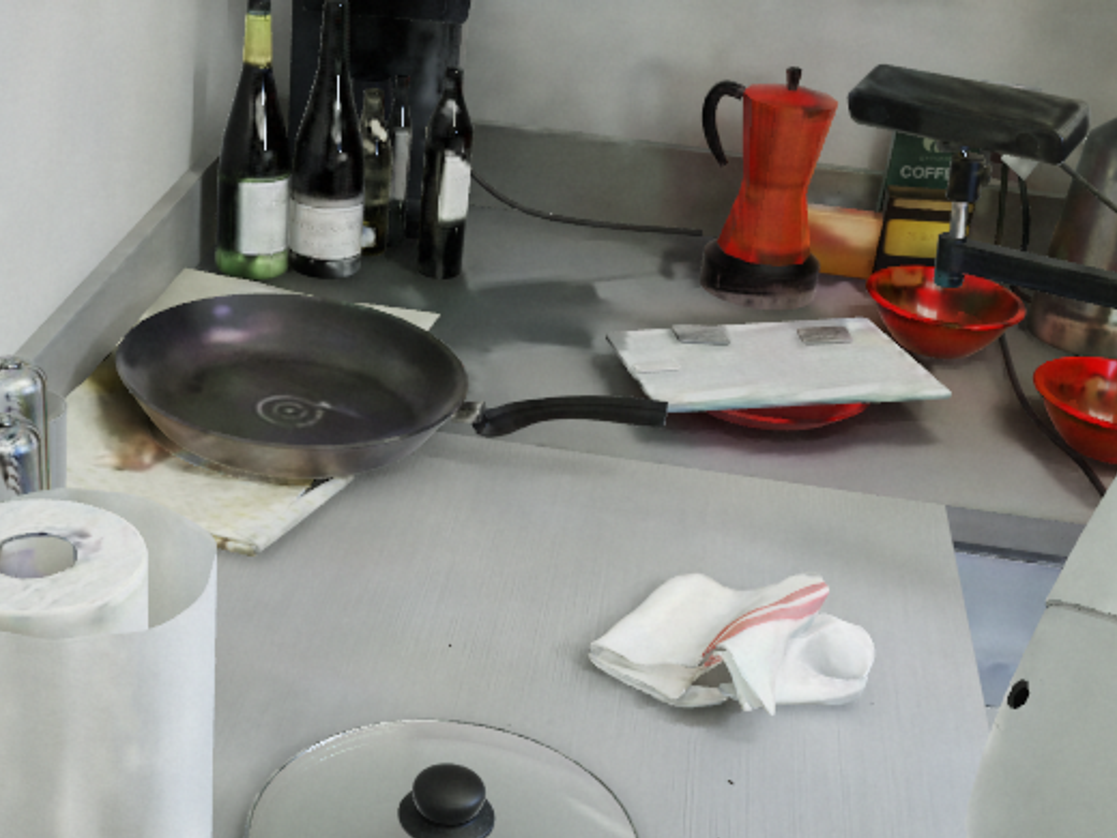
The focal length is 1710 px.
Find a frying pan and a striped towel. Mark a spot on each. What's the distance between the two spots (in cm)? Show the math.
Frying pan: at (254, 379), depth ≈ 161.7 cm
Striped towel: at (778, 654), depth ≈ 122.7 cm
Offset in the image plane ≈ 48.2 cm
Depth offset = 161.7 - 122.7 = 39.0 cm
Total distance = √(offset in the image plane² + depth offset²) = √(48.2² + 39.0²) = 62.0 cm
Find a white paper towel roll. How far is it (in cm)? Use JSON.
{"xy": [61, 583], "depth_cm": 79.1}
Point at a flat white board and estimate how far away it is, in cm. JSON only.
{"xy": [858, 364], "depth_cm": 171.5}
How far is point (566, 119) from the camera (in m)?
2.068
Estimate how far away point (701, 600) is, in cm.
133.6
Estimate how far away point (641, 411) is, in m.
1.477
